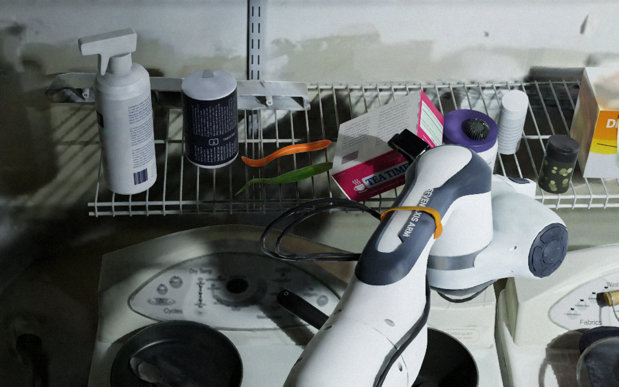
From one end to the other, the small black can located at (552, 173) is roughly 0.1 m.
The range from the camera to the dark blue can located at (219, 136) is 1.6 m.
The range from the camera to the small black can located at (552, 173) is 1.6 m.
From the lens, the white bottle located at (123, 152) is about 1.6 m away.
